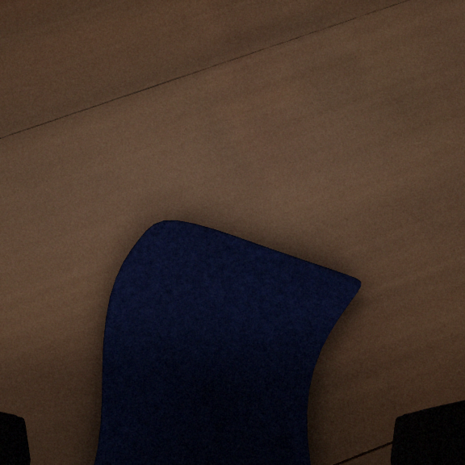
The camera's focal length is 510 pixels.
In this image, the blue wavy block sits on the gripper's left.
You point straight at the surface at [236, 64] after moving 1cm right and 7cm up.
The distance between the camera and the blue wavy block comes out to 16cm.
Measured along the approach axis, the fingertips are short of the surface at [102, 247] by 9cm.
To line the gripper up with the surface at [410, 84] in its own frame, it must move 7cm up.
